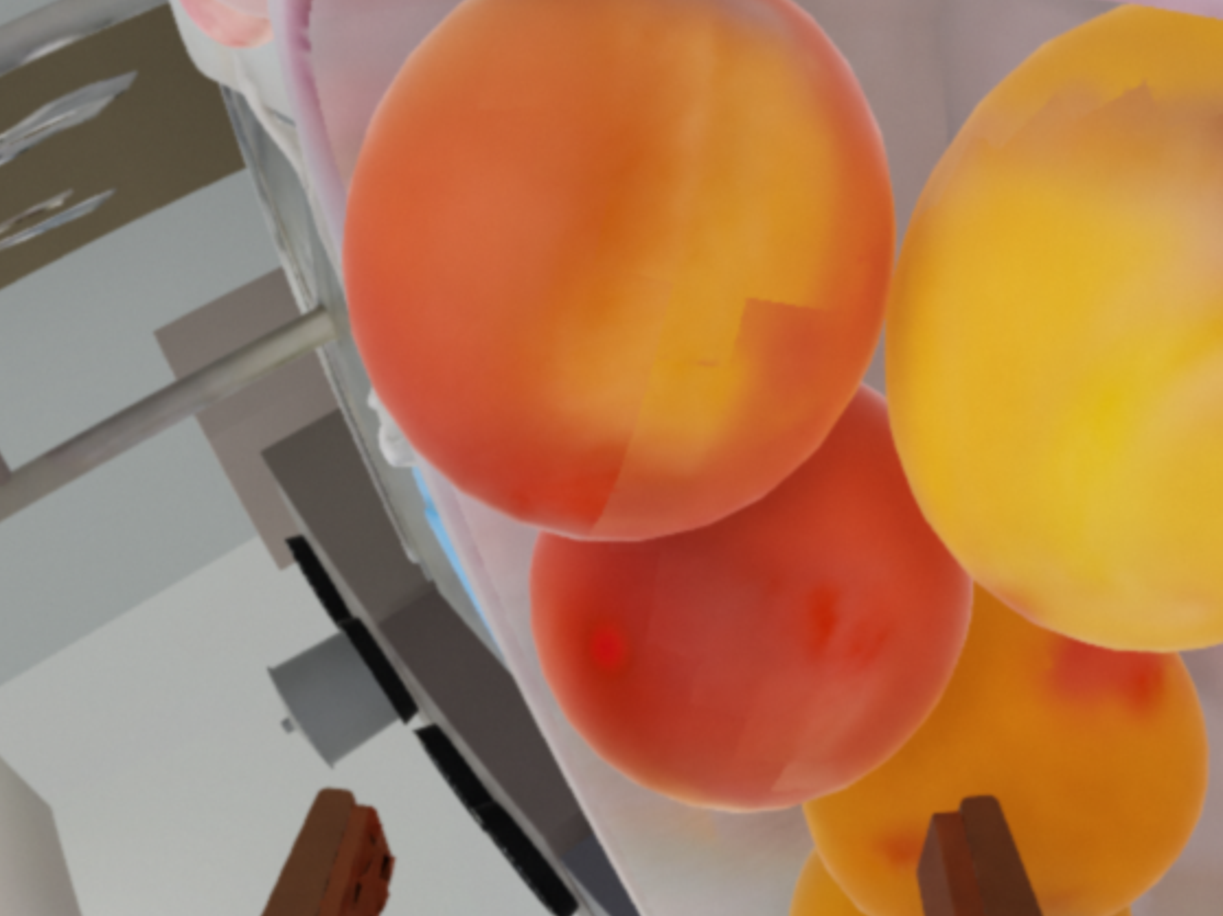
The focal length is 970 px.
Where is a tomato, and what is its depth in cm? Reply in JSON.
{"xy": [713, 218], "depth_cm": 6.8}
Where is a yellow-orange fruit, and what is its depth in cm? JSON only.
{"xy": [1184, 211], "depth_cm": 6.2}
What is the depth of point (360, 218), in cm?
7.6
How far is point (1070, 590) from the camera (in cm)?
7.4
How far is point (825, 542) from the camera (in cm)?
9.3
